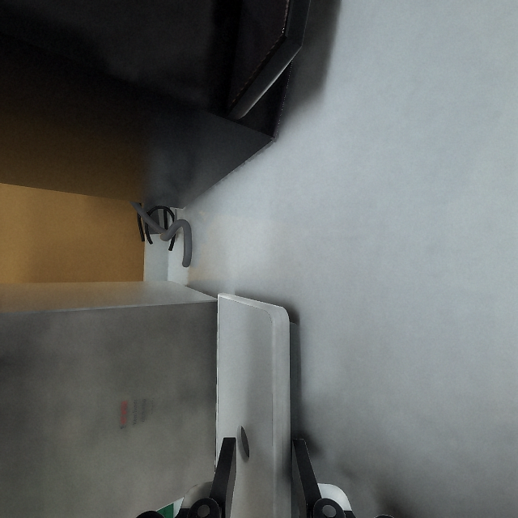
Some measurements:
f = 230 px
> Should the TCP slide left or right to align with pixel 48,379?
Left, no doubt.
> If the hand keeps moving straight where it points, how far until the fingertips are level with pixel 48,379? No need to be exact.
It's 2 cm.
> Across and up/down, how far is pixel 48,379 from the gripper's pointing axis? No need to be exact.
Move 15 cm left and 3 cm up.
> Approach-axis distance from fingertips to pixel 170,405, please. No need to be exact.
About 7 cm.
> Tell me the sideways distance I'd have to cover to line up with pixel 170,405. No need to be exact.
8 cm left, approximately.
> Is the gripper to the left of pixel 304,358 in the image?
yes
